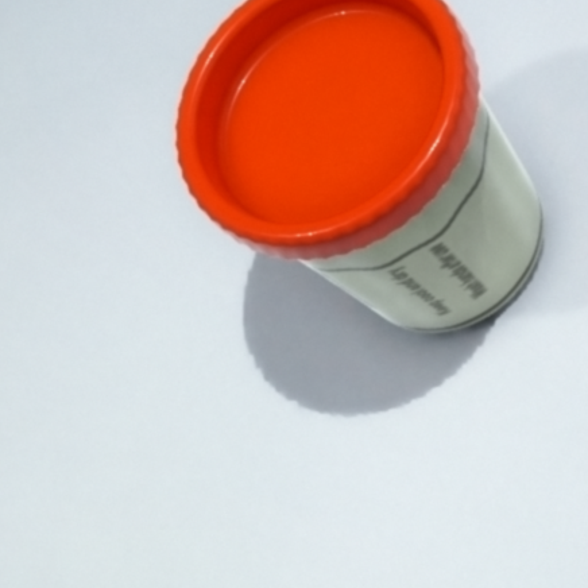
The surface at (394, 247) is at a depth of 30.6 cm.
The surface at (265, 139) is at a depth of 31.5 cm.
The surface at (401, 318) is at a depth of 33.7 cm.
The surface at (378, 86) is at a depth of 30.8 cm.
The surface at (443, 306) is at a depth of 33.0 cm.
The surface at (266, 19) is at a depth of 31.8 cm.
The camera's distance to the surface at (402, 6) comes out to 30.9 cm.
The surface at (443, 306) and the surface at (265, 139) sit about 4.4 cm from each other.
